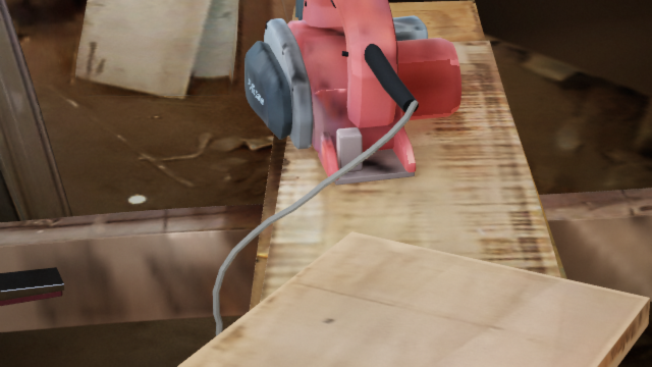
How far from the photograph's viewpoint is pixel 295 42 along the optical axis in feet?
3.568

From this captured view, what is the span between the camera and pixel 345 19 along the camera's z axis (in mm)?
1006

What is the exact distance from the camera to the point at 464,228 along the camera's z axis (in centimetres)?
93.1

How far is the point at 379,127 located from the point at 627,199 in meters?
0.199

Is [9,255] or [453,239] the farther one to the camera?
[9,255]

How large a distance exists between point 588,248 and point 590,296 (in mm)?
225

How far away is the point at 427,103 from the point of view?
107.6cm

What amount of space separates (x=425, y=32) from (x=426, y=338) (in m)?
0.431

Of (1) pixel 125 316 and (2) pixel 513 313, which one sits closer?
(2) pixel 513 313

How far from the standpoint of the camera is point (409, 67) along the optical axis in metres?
1.067

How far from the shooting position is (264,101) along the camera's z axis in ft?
3.540

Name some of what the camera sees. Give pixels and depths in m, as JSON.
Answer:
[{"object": "grey planer cord", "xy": [360, 160], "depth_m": 0.913}]

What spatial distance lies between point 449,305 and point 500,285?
0.130 feet

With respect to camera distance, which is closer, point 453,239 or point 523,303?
point 523,303

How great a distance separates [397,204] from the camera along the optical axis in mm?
973

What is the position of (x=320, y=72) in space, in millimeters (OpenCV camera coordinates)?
(-4, -87, 1049)

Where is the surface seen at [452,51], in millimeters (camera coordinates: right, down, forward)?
(102, -107, 1081)

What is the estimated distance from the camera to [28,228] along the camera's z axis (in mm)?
1048
